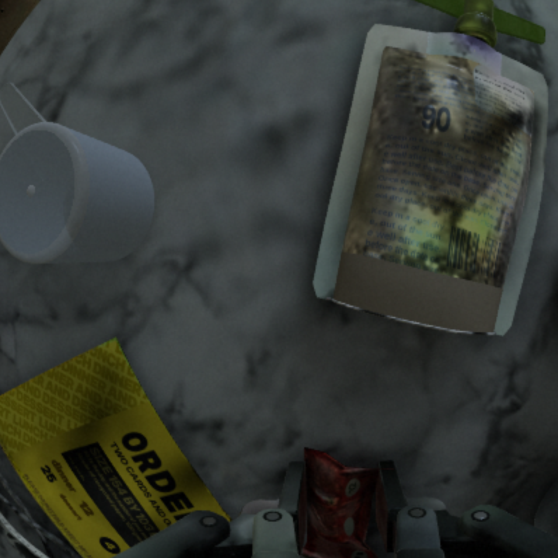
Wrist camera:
Operator: How far does the food pouch at (418, 133) lie from the point of view of this shot (inches)? Return JSON.
Robot: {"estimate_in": 4.3}
Operator: Of the red packet at (338, 536) and the surface at (386, 180), which is a longer way from the camera? Return JSON.
Robot: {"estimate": "red packet at (338, 536)"}
Operator: Give the depth of the yellow flat packet at (87, 433) relative to the camera. (Unit: inches) Return JSON.
Robot: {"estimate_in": 6.4}
Operator: Tell me the distance from the viewpoint to the small white translucent cup at (56, 175). (Unit: inches) Return JSON.
Robot: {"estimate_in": 4.1}
Operator: What's the distance from my viewpoint to the surface at (492, 274) (inches)? Return JSON.
Robot: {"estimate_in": 4.4}
Operator: Depth of the surface at (142, 244) from the viewer (inches)? Return JSON.
Robot: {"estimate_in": 6.0}
Operator: farther from camera: the surface at (145, 369) than the surface at (501, 164)? Return JSON.
Robot: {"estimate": true}
